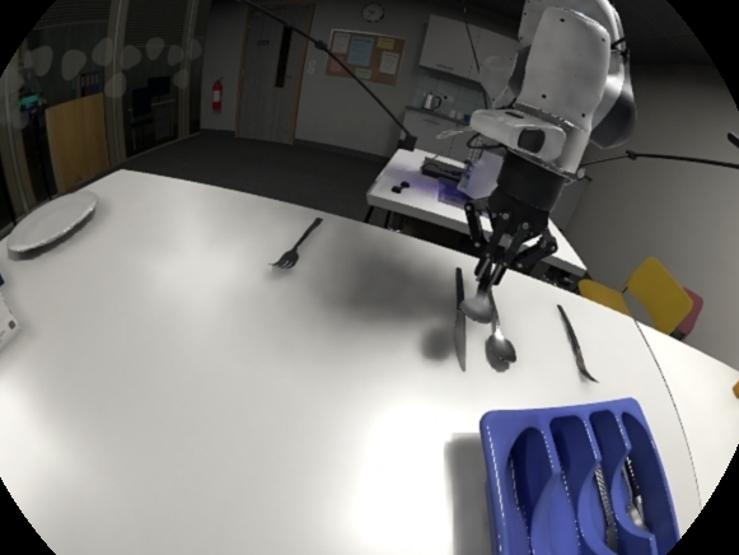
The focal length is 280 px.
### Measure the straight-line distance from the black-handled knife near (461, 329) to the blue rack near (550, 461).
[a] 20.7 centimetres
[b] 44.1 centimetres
[a]

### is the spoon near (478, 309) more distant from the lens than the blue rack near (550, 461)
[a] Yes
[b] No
[a]

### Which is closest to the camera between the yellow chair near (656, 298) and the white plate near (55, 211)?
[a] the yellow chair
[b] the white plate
[b]

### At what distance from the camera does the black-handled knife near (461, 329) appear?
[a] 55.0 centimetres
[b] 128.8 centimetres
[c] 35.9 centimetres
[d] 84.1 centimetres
[c]

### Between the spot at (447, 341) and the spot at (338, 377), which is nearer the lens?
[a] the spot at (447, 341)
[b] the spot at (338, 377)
[b]

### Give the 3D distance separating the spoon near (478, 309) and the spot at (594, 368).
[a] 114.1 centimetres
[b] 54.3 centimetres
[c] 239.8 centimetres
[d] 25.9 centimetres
[d]

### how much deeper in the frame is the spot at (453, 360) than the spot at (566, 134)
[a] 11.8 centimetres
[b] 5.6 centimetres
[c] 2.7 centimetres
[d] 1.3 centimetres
[a]

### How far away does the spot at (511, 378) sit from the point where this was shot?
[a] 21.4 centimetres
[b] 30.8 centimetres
[b]

